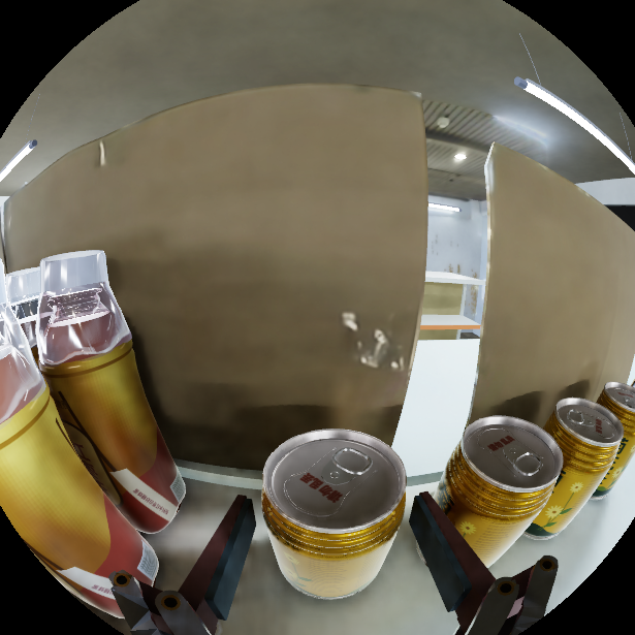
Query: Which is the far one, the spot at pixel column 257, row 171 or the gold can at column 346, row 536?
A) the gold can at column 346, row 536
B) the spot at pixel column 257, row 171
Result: B
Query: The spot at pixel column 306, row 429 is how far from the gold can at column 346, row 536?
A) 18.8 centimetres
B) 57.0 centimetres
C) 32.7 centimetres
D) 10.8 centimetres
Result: D
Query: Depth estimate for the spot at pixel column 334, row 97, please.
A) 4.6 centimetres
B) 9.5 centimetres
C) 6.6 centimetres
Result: B
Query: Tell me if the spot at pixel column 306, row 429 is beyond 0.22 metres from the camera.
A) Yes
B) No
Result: B
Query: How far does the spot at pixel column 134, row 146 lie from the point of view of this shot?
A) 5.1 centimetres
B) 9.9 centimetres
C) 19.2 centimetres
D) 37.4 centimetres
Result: B
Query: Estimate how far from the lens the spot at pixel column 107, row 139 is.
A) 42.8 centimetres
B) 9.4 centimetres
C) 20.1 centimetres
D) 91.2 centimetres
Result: B
